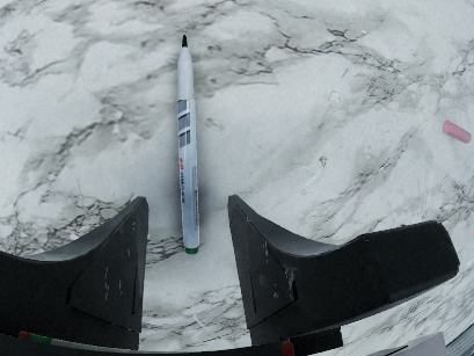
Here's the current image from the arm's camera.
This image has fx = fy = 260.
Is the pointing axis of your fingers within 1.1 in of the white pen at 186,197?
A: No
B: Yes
B
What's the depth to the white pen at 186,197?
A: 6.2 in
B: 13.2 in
A
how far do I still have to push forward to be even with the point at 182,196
0.4 in
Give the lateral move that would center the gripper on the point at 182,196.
left: 0.1 in
